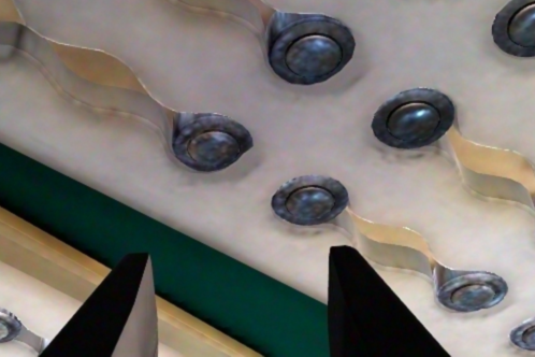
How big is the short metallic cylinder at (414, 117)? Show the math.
Physical span: about 1.2 cm
Opposite edges: (376, 137), (450, 100)
Span in pixels = sqrt((450 - 376)^2 + (137 - 100)^2) = 83 px
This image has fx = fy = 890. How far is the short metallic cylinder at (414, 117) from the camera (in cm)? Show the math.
Depth = focal length * physical span / span in pixels = 890 * 1.2 / 83 = 12.9 cm
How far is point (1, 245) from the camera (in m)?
0.172
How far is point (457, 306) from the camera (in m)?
0.161
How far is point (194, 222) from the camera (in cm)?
14.3
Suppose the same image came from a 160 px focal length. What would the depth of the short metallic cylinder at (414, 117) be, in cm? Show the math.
Depth = focal length * physical span / span in pixels = 160 * 1.2 / 83 = 2.3 cm
